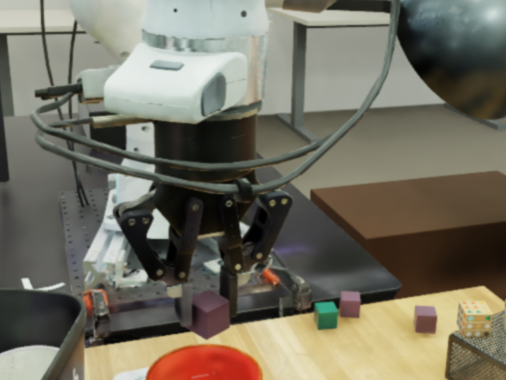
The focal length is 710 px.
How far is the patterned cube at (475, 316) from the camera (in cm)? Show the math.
Actual size ≈ 4.0 cm
Edges: (475, 301), (475, 337)
Size in the image = 337 - 301 = 36 px
Depth = focal length * actual size / size in the image = 710 * 4.0 / 36 = 78.9 cm
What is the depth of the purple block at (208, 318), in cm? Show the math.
Actual size ≈ 3.8 cm
Edges: (205, 338), (214, 292)
Size in the image = sqrt((214 - 205)^2 + (338 - 292)^2) = 47 px
Depth = focal length * actual size / size in the image = 710 * 3.8 / 47 = 57.4 cm
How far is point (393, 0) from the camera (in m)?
0.595
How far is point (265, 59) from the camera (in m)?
0.494
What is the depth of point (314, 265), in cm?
109.0
